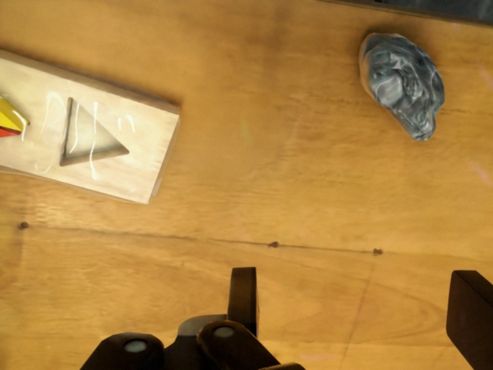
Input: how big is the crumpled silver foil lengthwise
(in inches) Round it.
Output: roughly 2 inches
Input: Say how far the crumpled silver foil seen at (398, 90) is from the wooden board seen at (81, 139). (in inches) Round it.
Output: roughly 6 inches
